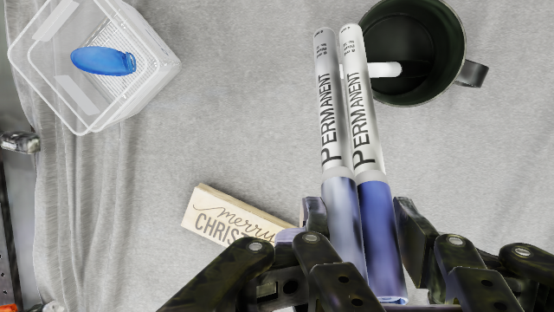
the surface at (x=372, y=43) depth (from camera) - 14.0in
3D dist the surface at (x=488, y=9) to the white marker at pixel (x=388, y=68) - 5.7in
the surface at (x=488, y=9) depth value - 14.1in
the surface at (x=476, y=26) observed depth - 14.3in
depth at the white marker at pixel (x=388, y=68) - 11.8in
